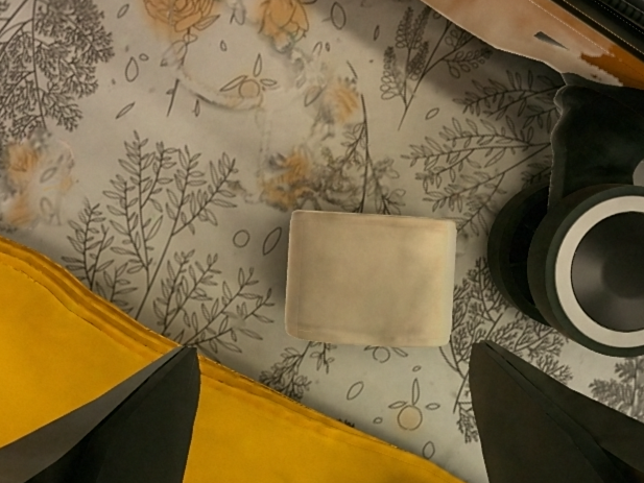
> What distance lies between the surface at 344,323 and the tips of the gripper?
0.064 m
